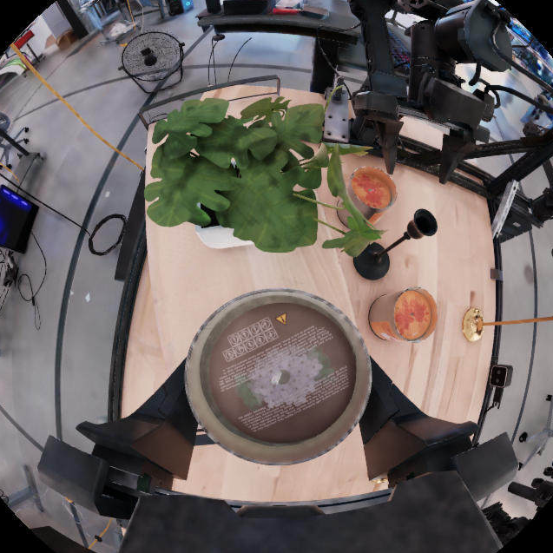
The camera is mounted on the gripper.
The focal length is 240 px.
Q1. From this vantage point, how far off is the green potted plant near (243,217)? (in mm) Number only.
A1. 155

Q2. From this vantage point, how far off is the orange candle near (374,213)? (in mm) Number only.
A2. 328

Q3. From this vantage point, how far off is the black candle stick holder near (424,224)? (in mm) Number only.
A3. 241

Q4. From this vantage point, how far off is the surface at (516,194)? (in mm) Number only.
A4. 417

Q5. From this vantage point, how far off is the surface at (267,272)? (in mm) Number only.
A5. 235

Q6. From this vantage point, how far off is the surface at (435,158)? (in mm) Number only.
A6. 383

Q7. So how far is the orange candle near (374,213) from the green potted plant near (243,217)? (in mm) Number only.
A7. 245

